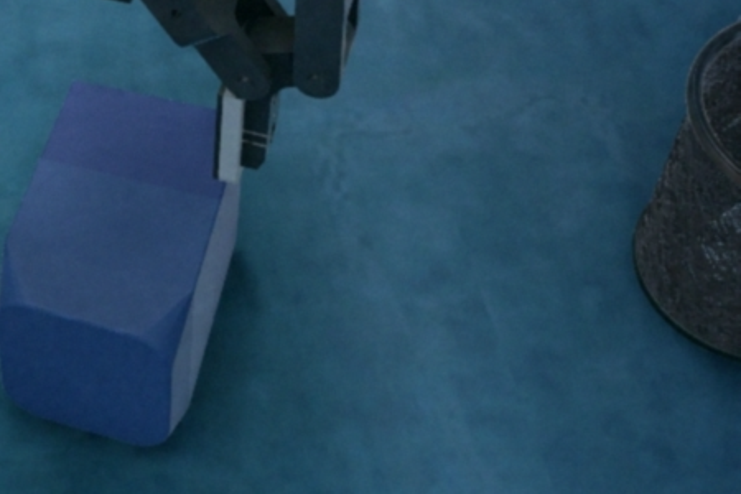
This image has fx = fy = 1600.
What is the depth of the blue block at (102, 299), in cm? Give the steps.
Physical size ~ 11.1 cm
Endpoints: (68, 424), (160, 97)
Size in the image = sqrt((160 - 68)**2 + (424 - 97)**2) = 340 px
Distance from the camera = focal length * physical size / size in the image = 1600 * 11.1 / 340 = 52.2 cm
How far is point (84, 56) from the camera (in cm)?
62.8
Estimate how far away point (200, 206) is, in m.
0.499
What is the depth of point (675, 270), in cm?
54.7
